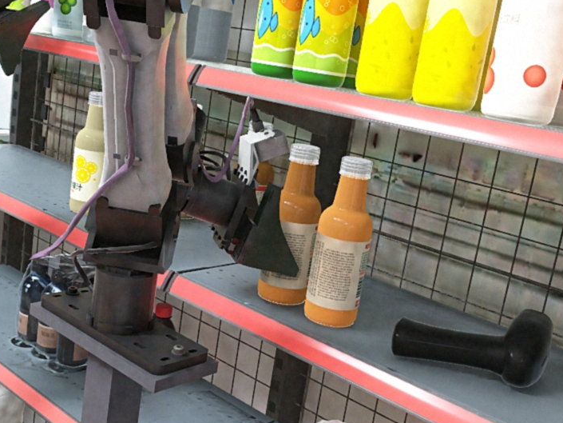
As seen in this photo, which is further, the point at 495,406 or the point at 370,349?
the point at 370,349

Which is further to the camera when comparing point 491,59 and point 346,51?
point 346,51

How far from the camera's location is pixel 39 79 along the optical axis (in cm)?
168.2

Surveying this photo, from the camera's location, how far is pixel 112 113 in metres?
0.62

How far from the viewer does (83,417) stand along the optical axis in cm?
74.8

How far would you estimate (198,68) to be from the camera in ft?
2.94

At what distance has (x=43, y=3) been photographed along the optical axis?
41.27 inches

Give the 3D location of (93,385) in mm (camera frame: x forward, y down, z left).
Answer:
(734, 179, 194)

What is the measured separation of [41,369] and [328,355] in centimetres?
69.8

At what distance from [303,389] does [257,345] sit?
130 mm

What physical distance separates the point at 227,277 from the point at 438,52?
16.78 inches

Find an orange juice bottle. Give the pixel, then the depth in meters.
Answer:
[335, 228], 0.822 meters

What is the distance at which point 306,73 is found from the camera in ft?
2.69

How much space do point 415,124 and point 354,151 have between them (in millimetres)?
491

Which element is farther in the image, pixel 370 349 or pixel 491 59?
pixel 370 349

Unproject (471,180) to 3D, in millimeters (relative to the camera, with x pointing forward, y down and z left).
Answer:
(1056, -46, -280)

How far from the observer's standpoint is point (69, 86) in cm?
170.0

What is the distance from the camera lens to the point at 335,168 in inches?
46.64
